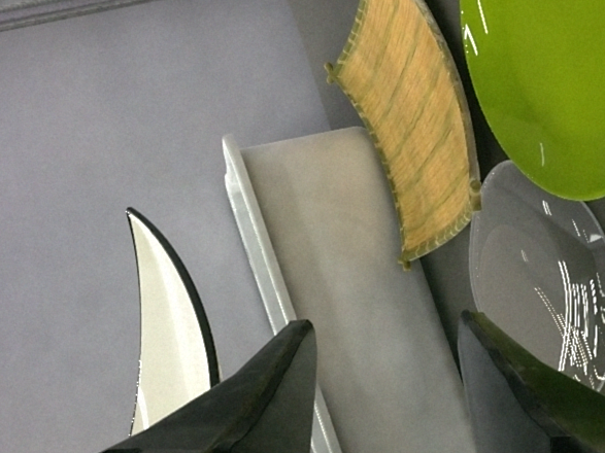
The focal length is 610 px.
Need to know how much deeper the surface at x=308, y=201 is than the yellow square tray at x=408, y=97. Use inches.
3.6
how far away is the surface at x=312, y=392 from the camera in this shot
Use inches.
5.5
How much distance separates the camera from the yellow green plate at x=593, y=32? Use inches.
10.0
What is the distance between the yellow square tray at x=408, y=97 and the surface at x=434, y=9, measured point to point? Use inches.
3.6
